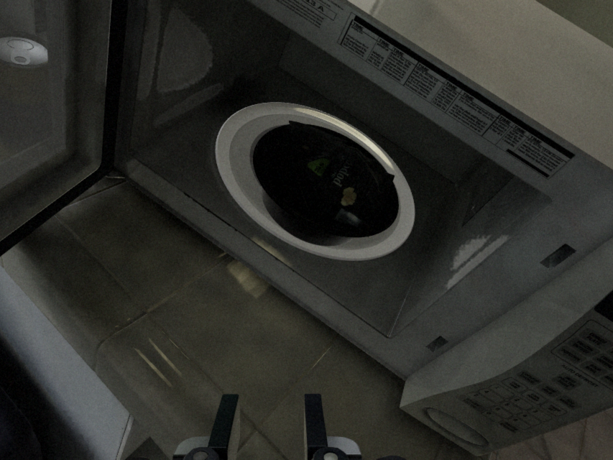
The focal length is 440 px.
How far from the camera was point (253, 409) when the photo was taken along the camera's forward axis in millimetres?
407

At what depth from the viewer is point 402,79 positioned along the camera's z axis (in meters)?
0.302

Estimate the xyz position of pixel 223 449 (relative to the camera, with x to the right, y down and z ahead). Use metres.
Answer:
(-0.029, 0.075, 0.149)

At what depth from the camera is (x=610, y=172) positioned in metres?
0.277

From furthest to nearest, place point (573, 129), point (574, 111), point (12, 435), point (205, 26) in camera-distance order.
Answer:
point (12, 435)
point (205, 26)
point (574, 111)
point (573, 129)

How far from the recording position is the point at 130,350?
15.35 inches

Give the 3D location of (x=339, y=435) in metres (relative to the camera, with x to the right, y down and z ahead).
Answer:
(0.032, 0.200, 0.426)

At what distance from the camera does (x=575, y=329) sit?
0.310m

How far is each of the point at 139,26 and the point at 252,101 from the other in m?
0.265

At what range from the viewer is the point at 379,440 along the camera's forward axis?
0.439 m

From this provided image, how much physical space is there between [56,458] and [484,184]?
3.430 ft

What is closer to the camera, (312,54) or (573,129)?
(573,129)

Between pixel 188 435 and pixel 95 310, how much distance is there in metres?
0.143

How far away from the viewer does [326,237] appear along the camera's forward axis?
472 mm

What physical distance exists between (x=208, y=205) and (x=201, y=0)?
0.206m

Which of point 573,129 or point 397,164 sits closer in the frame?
point 573,129

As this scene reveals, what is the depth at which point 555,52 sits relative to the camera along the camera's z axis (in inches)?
16.04
